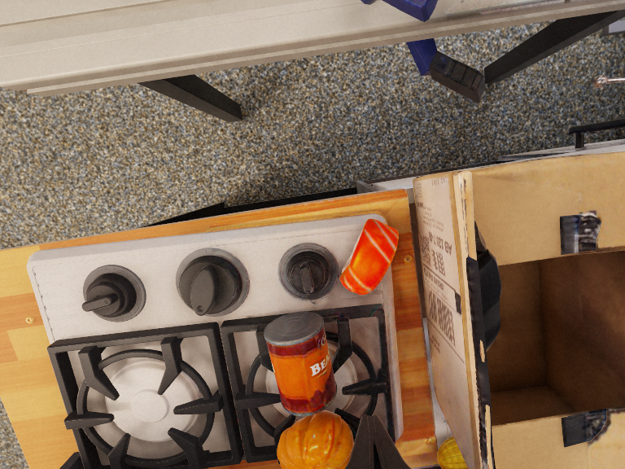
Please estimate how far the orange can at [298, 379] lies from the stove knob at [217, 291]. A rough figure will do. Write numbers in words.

nine centimetres

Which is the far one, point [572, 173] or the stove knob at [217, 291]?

the stove knob at [217, 291]

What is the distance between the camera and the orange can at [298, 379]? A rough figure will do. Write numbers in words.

twenty-four centimetres

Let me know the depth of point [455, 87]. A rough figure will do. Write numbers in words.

twenty-nine centimetres

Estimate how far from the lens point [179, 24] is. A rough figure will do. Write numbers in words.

twenty-four centimetres

